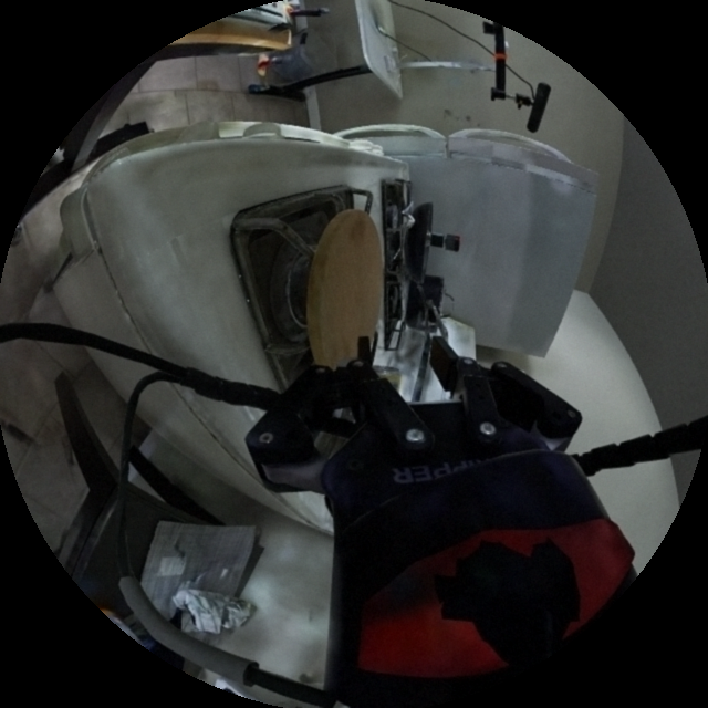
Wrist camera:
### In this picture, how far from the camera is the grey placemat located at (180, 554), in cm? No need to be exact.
About 25 cm

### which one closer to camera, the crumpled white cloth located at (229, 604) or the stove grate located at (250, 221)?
The stove grate

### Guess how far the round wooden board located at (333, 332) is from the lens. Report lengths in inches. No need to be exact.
About 8 in

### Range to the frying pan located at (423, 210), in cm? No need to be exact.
About 45 cm

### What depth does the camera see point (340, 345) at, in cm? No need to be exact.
About 22 cm

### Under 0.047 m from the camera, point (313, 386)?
Nope

